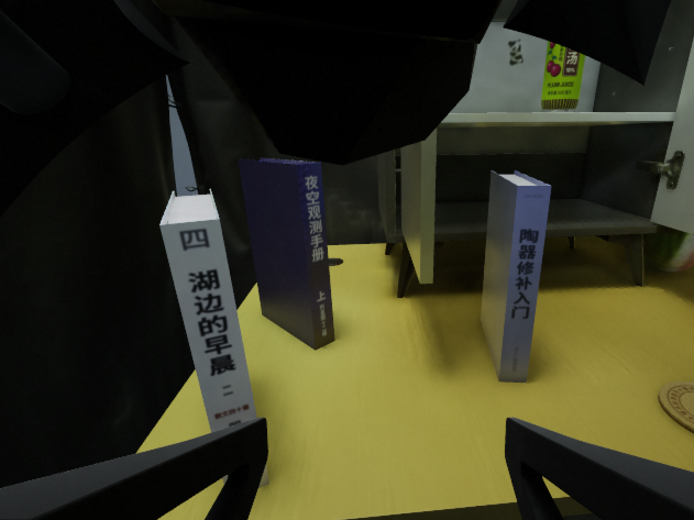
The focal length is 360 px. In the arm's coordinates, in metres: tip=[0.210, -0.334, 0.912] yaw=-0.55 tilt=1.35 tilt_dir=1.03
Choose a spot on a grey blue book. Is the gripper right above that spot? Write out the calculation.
Grey blue book: pixel (510, 249)
Going straight down, the gripper lands: below the picture
Offset right in the picture ≈ 0.130 m
Offset up in the picture ≈ 0.298 m
Picture right, in the arm's axes = (cos(yaw), sin(yaw)) = (cos(-0.55), sin(-0.55)) = (0.853, -0.523)
Picture up, in the arm's axes = (-sin(yaw), cos(yaw)) = (0.523, 0.853)
Move = offset right × picture right + offset up × picture up = 0.130 × (0.853, -0.523) + 0.298 × (0.523, 0.853) = (0.267, 0.186) m
New position = tip + move = (0.210, -0.334) + (0.267, 0.186) = (0.477, -0.148) m
Distance to move = √(0.267² + 0.186²) = 0.325 m
Lined up (within 0.02 m)? 0.325 ≥ 0.02, so no
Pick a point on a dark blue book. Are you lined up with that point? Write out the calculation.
Dark blue book: pixel (304, 302)
Going straight down, the gripper lands: below the picture
Offset right in the picture ≈ -0.133 m
Offset up in the picture ≈ 0.381 m
Picture right, in the arm's axes = (cos(yaw), sin(yaw)) = (cos(-0.55), sin(-0.55)) = (0.853, -0.523)
Picture up, in the arm's axes = (-sin(yaw), cos(yaw)) = (0.523, 0.853)
Move = offset right × picture right + offset up × picture up = -0.133 × (0.853, -0.523) + 0.381 × (0.523, 0.853) = (0.086, 0.395) m
New position = tip + move = (0.210, -0.334) + (0.086, 0.395) = (0.296, 0.061) m
Distance to move = √(0.086² + 0.395²) = 0.404 m
Lined up (within 0.02 m)? 0.404 ≥ 0.02, so no
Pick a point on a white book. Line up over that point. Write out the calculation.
White book: pixel (198, 253)
Going straight down, the gripper lands: below the picture
Offset right in the picture ≈ -0.133 m
Offset up in the picture ≈ 0.144 m
Picture right, in the arm's axes = (cos(yaw), sin(yaw)) = (cos(-0.55), sin(-0.55)) = (0.853, -0.523)
Picture up, in the arm's axes = (-sin(yaw), cos(yaw)) = (0.523, 0.853)
Move = offset right × picture right + offset up × picture up = -0.133 × (0.853, -0.523) + 0.144 × (0.523, 0.853) = (-0.038, 0.192) m
New position = tip + move = (0.210, -0.334) + (-0.038, 0.192) = (0.172, -0.142) m
Distance to move = √((-0.038)² + 0.192²) = 0.196 m
Already lined up (within 0.02 m)? 0.196 ≥ 0.02, so no
